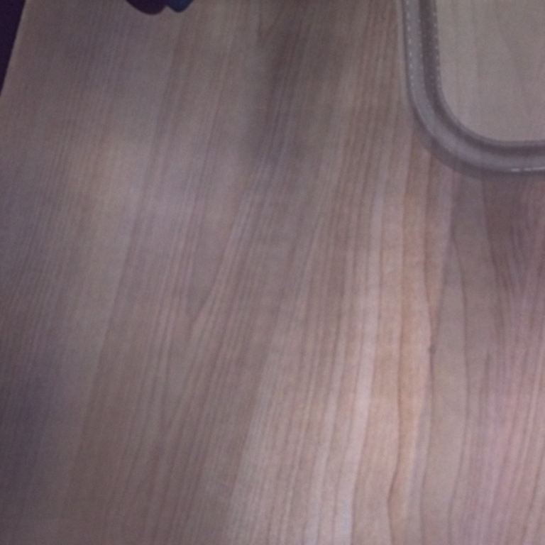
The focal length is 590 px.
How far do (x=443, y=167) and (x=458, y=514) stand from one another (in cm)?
16.1

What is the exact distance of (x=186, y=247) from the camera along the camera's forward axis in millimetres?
286

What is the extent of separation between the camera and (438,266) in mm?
279

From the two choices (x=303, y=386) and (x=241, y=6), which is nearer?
(x=303, y=386)

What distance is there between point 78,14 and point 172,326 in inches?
6.61

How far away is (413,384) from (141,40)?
0.22 metres

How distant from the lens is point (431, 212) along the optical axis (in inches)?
11.10

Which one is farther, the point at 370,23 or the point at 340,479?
the point at 370,23

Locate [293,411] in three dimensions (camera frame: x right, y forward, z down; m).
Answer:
(0.010, 0.275, 0.064)

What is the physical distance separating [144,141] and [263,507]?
184mm

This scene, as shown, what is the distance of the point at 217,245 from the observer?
28.6 cm

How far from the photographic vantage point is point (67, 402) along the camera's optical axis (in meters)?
0.28

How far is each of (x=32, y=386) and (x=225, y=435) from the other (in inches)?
3.75

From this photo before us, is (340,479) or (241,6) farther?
(241,6)

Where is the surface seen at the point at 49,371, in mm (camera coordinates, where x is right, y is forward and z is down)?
(-107, 283, 47)

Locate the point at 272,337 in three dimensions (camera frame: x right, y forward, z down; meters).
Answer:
(0.000, 0.279, 0.031)

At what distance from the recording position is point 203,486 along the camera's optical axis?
273mm

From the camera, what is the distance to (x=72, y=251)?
0.29 metres

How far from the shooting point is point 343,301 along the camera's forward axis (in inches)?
11.00

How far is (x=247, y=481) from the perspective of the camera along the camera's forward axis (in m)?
0.27

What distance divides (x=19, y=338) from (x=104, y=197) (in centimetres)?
7.9
